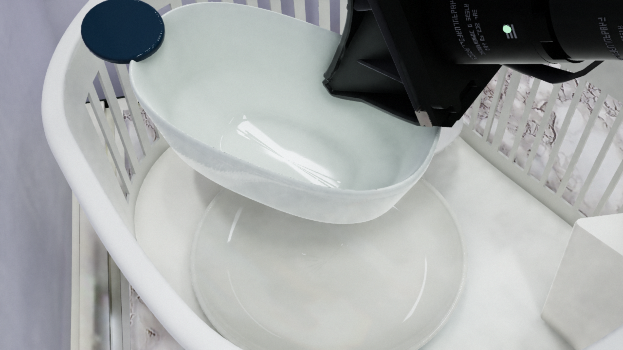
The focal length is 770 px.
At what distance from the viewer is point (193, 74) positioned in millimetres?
438

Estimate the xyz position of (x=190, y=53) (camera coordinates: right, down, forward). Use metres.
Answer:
(-0.067, -0.067, 0.428)

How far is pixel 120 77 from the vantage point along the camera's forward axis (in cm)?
55.0

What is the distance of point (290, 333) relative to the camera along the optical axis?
1.662ft

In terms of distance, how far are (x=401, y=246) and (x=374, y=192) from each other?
0.660ft

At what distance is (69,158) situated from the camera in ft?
1.359

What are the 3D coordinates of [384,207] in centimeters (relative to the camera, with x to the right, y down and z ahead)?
(3.6, 1.6, 38.6)

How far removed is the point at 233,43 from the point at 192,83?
0.111 ft

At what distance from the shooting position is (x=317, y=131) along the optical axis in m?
0.451

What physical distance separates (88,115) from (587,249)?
319 millimetres

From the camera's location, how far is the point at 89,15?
0.401 meters

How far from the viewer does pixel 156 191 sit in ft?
1.972

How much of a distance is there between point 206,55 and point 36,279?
0.184 m

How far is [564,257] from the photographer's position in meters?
0.466

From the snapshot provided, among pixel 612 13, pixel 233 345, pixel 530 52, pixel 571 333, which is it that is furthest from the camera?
pixel 571 333

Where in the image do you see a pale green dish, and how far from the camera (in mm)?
[210, 80], 444 mm

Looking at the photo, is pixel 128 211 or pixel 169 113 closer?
pixel 169 113

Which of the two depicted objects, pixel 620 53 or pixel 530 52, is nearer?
pixel 620 53
